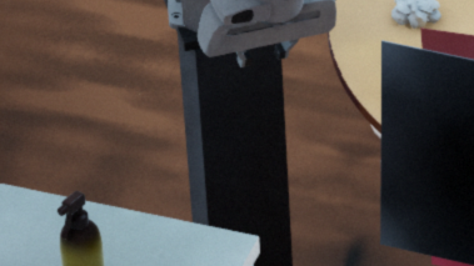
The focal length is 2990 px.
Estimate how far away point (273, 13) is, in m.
4.163
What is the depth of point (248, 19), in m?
4.162
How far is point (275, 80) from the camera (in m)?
4.843
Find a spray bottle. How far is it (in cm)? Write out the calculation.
Position in the image: (88, 265)
Endpoints: (60, 252), (102, 247)
Apparent span = sqrt((102 - 60)^2 + (252 - 247)^2) = 42 px
Actual span: about 5.9 cm
Distance from the camera = focal length * actual span / apparent span = 2990 * 5.9 / 42 = 420.0 cm
